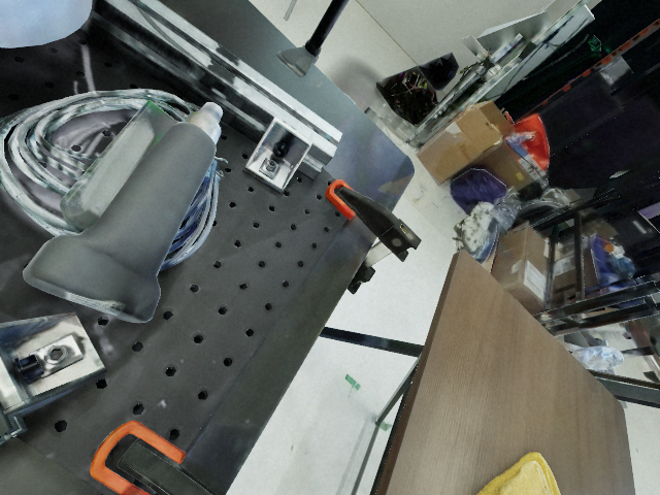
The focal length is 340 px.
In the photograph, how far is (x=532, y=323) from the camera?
0.602 m

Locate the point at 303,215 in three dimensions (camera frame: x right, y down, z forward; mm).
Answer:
(-25, -30, 321)

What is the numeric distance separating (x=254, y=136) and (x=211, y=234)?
0.111m

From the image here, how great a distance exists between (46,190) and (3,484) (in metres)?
0.162

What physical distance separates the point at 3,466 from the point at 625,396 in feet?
2.851

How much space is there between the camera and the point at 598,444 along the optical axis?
0.550 meters

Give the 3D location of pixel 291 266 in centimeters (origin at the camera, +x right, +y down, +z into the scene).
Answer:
(-3.3, 1.6, 29.0)

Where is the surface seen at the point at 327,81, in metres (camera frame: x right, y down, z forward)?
(-0.003, -0.219, 0.454)

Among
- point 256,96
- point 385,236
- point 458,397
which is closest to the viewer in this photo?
point 256,96

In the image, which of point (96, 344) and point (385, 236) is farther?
point (385, 236)

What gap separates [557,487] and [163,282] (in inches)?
21.15

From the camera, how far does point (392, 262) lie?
60.15 inches

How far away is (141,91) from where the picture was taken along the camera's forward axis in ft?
0.888

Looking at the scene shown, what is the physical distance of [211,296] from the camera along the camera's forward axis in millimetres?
245

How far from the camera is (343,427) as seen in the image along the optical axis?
1.085 meters

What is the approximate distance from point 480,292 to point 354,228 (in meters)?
0.306

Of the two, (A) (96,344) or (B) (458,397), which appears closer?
(A) (96,344)

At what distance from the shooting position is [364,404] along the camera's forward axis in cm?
115.7

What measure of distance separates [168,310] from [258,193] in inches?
4.98

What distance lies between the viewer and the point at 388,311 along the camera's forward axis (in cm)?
139.1

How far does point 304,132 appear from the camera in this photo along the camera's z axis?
31.0 cm

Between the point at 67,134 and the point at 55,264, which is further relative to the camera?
the point at 67,134

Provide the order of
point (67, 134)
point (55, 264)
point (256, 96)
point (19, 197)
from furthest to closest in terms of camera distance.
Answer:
point (256, 96)
point (67, 134)
point (19, 197)
point (55, 264)
